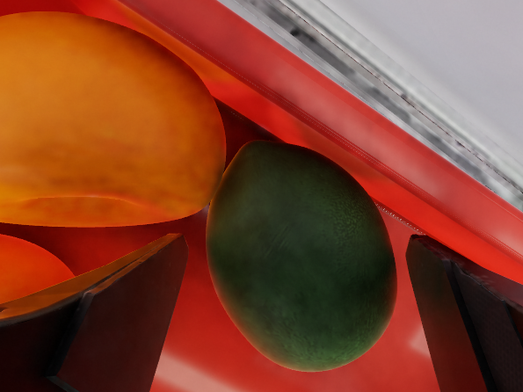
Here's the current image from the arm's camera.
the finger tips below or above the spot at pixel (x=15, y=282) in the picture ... above
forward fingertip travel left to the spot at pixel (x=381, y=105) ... 0.101 metres
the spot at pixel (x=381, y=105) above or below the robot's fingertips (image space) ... above
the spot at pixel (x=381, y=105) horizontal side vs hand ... right
